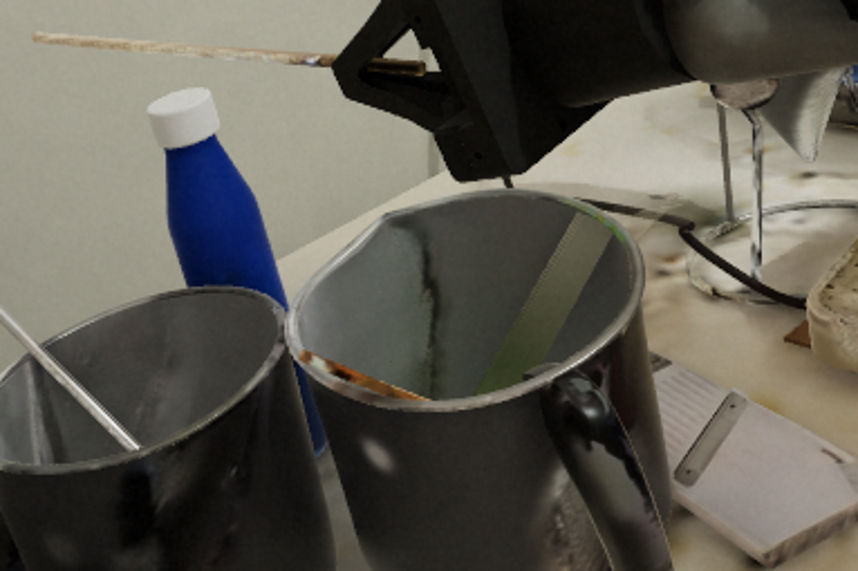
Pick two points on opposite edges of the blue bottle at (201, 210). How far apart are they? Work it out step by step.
True span ≈ 5.0 cm
Opposite edges: (168, 222), (252, 194)
Span in pixels = √((252 - 168)² + (222 - 194)²) = 89 px
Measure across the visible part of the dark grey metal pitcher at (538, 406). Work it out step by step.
True span ≈ 15.2 cm
Opposite edges: (325, 432), (656, 392)
Span in pixels = √((656 - 325)² + (432 - 392)²) = 333 px
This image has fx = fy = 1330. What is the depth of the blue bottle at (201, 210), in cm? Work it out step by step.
Distance = focal length · true span / span in pixels = 1330 · 5.0 / 89 = 74.7 cm
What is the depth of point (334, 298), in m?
0.694
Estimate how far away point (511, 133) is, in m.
0.396
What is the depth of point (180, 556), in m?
0.604
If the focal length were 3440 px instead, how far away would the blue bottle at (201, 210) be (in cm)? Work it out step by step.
Distance = focal length · true span / span in pixels = 3440 · 5.0 / 89 = 193.3 cm
